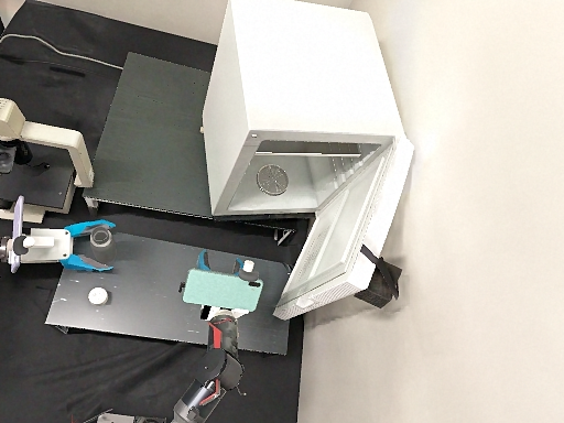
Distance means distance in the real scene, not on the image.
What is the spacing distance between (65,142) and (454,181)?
786mm

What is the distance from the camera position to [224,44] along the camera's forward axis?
88.3 cm

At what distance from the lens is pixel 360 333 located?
0.900m

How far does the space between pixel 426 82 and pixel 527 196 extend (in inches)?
15.29

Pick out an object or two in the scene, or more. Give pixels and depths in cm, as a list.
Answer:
- petri dish lid (271,185): 111.7 cm
- grey bottle (101,242): 88.4 cm
- white incubator (286,62): 79.7 cm

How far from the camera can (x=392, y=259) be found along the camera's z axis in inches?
32.72

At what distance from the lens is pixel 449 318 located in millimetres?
637

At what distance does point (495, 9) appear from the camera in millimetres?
674

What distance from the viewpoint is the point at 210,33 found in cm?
154.2

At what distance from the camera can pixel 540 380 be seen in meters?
0.473

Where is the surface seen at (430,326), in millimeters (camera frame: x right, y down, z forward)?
(253, 196, 679)

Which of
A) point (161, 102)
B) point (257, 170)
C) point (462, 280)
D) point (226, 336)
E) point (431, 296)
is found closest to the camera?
point (462, 280)

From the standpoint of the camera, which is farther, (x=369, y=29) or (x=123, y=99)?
(x=123, y=99)

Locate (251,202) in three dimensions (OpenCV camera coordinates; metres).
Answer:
(-0.084, -0.026, 1.102)

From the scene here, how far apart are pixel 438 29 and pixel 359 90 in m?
0.209

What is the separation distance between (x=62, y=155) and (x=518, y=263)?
1.050 meters

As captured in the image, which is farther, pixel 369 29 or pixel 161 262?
pixel 161 262

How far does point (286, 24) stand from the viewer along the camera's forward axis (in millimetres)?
836
